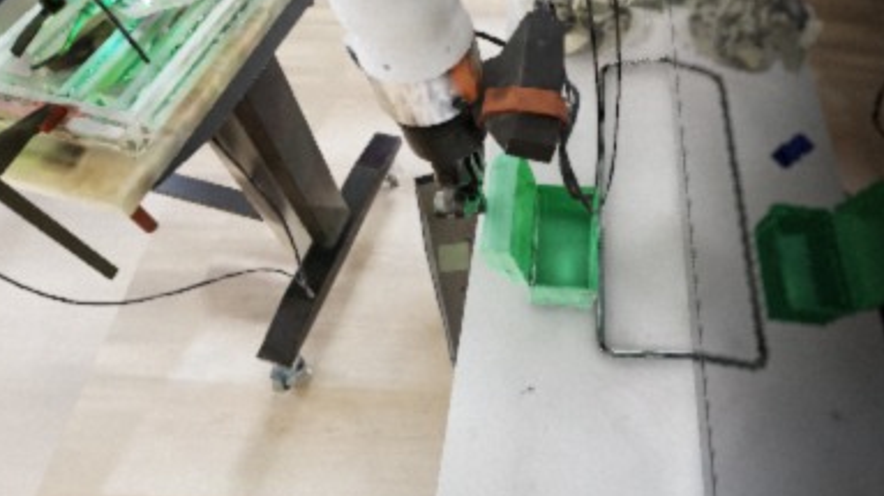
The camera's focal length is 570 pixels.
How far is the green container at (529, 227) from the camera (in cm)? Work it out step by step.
True size: about 14.9 cm
Opposite edges: (533, 304), (549, 184)
Apparent size = sqrt((549 - 533)^2 + (304 - 184)^2) = 121 px
Depth = focal length * true size / apparent size = 570 * 14.9 / 121 = 70.2 cm
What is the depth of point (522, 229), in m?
0.66
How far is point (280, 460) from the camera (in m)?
1.14
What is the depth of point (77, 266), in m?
1.37
